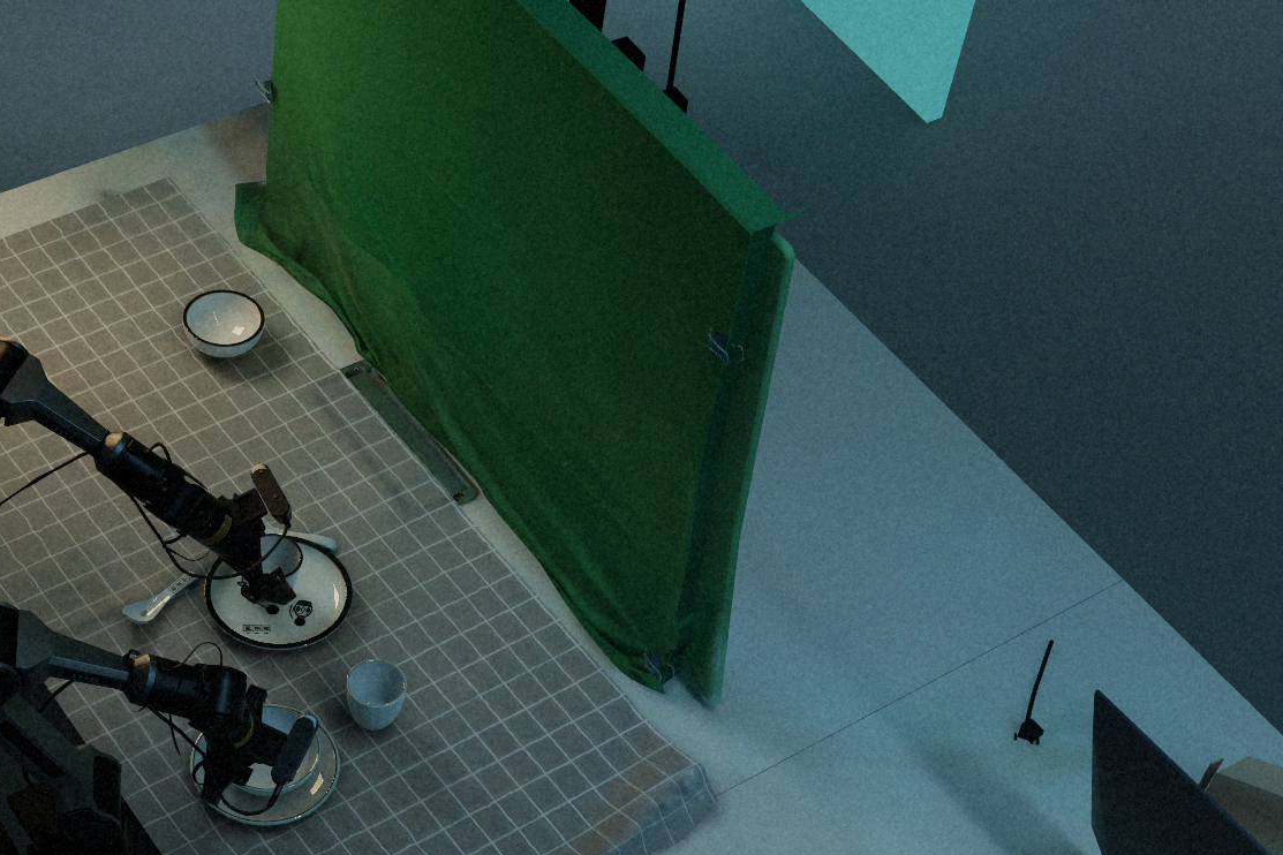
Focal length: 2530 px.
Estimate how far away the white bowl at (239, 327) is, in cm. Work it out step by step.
Real size ≈ 11.3 cm
Opposite edges: (183, 323), (265, 323)
Size in the image = 265 - 183 = 82 px
Depth = focal length * real size / size in the image = 2530 * 11.3 / 82 = 348.6 cm
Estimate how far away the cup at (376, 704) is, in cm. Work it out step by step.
Real size ≈ 8.8 cm
Opposite edges: (376, 659), (376, 730)
Size in the image = 730 - 659 = 71 px
Depth = focal length * real size / size in the image = 2530 * 8.8 / 71 = 313.6 cm
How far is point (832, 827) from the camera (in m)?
3.128
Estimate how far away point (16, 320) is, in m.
3.542
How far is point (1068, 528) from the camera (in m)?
3.502
